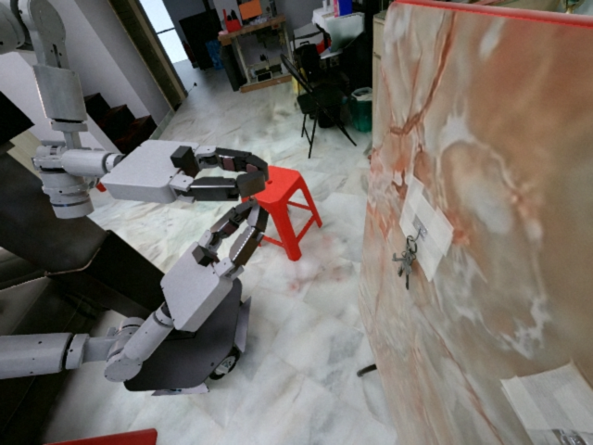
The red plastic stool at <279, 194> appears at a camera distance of 1196 millimeters.
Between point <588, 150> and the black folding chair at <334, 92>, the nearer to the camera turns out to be point <588, 150>.
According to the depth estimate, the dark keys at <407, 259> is 325 millimeters from the camera.
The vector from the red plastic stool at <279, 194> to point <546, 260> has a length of 1083 millimeters.
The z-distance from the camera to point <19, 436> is 1002 millimeters.
